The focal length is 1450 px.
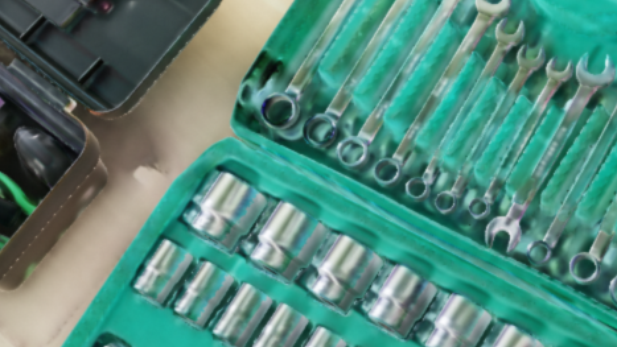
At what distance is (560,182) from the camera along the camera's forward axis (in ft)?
3.15

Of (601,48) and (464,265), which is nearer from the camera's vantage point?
(464,265)

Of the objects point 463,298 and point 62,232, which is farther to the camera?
point 62,232

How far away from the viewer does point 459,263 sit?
946mm

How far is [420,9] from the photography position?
104.2 cm

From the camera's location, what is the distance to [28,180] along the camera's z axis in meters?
1.10

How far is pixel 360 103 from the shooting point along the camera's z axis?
104.1cm

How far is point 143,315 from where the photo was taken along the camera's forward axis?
1.00 m

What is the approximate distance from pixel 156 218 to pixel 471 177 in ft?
0.73

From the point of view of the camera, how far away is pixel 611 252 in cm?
95.2

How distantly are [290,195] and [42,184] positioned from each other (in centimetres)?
19.8

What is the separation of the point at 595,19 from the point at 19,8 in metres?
0.43

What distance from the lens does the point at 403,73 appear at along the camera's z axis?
1036 mm

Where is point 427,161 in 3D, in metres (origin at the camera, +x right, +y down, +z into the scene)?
(0.083, -0.008, 1.015)

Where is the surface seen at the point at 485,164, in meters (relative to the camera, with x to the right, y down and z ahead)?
(0.120, -0.006, 0.980)

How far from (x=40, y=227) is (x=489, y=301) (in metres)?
0.32

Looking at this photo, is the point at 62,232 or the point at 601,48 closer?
the point at 601,48

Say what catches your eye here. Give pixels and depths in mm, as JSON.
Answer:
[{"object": "open spanner", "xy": [572, 118], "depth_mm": 979}]
